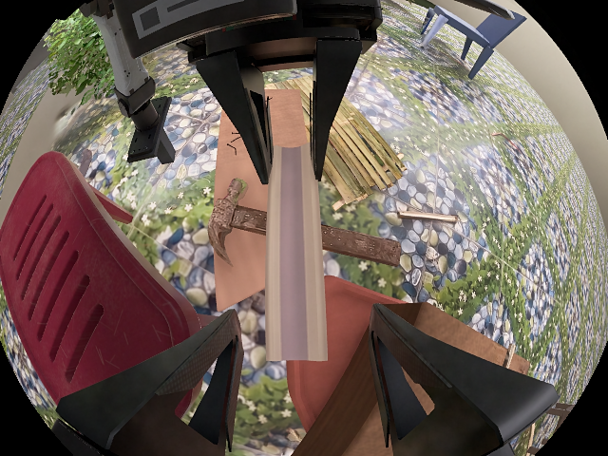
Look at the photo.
Seen from the camera, the spot at (291, 66) lies at a depth of 12.2 cm.
Seen from the camera, the rusty brown hammer at (225, 207) lies at a depth of 28.8 cm.
Seen from the camera, the spot at (352, 286) lies at a depth of 25.8 cm.
